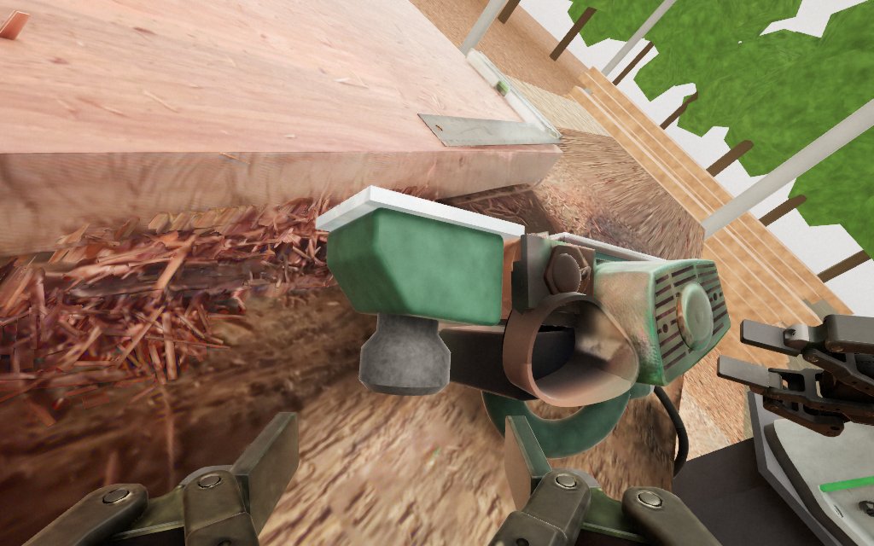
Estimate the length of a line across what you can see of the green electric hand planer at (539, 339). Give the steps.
Real size ≈ 20.7 cm
Endpoints: (346, 297), (686, 372)
Apparent size = √((686 − 346)² + (372 − 297)²) = 348 px
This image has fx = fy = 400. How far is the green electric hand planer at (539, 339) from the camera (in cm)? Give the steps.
Distance = focal length × real size ÷ apparent size = 400 × 20.7 ÷ 348 = 23.8 cm
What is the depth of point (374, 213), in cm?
19.9
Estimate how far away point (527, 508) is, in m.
0.090
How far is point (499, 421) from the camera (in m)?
0.282
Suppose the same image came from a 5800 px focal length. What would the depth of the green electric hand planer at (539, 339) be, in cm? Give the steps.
Distance = focal length × real size ÷ apparent size = 5800 × 20.7 ÷ 348 = 345.0 cm
